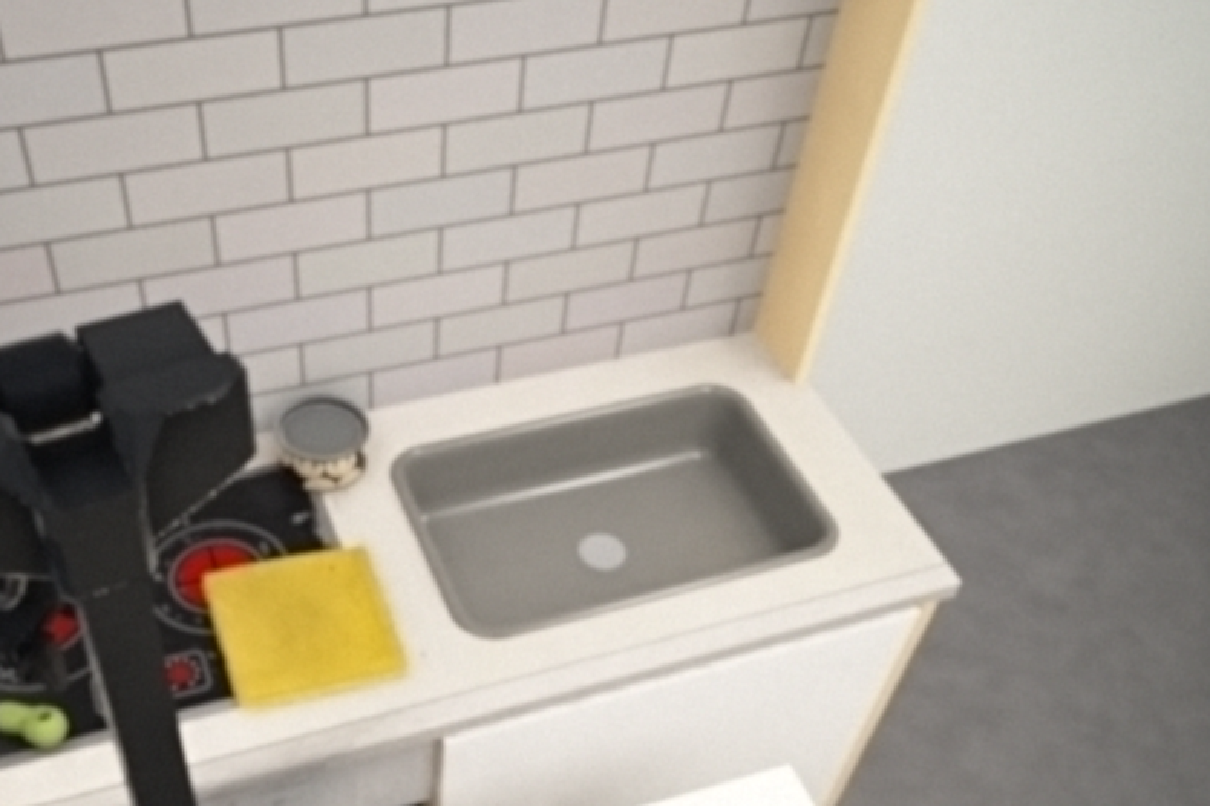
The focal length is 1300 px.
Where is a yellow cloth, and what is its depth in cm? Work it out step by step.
Position in the image: (307, 639)
Opposite edges: (220, 643), (387, 606)
Span in the image = sqrt((387 - 220)^2 + (643 - 606)^2) = 171 px
Physical span ≈ 10.9 cm
Depth = focal length * physical span / span in the image = 1300 * 10.9 / 171 = 82.9 cm
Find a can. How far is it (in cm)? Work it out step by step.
Position in the image: (305, 448)
Opposite edges: (276, 443), (367, 443)
Span in the image = 367 - 276 = 91 px
Physical span ≈ 6.3 cm
Depth = focal length * physical span / span in the image = 1300 * 6.3 / 91 = 90.0 cm
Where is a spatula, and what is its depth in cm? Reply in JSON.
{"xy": [2, 714], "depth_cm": 76.7}
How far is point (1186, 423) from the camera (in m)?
2.117
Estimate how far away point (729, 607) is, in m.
0.866
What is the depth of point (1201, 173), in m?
1.742
